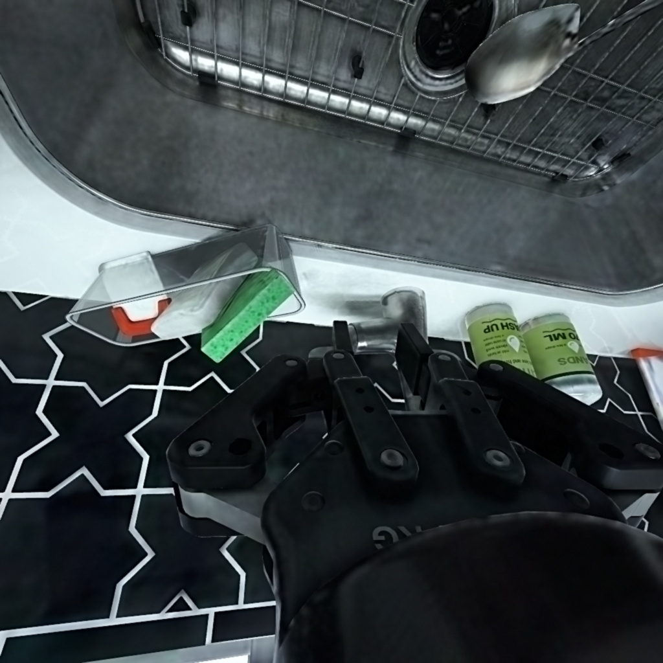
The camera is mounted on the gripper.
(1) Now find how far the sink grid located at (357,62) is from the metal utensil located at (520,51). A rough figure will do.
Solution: ~18 cm.
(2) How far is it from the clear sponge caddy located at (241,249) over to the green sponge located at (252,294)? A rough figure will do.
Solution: ~7 cm.
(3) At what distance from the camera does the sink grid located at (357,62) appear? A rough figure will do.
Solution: ~37 cm.
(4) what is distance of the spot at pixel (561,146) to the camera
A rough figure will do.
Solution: ~48 cm.
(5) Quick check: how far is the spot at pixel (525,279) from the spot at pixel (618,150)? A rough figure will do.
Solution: ~28 cm.
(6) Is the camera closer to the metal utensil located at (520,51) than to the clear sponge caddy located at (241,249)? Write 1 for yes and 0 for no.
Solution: 0
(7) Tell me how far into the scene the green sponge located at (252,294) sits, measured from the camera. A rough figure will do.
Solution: ~23 cm.
